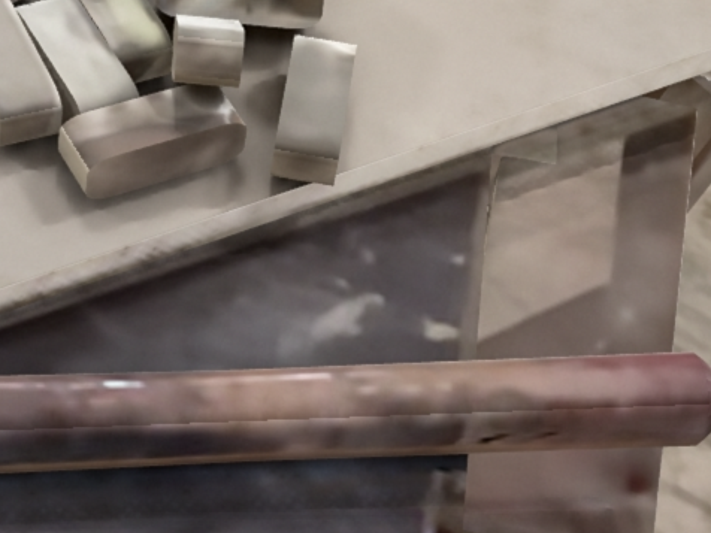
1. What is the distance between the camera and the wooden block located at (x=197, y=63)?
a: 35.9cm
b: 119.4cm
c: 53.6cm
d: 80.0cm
d
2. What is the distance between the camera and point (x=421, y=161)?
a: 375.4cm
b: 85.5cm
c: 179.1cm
b
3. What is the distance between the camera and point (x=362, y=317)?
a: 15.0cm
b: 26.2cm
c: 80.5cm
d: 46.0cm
c
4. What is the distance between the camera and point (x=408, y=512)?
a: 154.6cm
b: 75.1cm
b
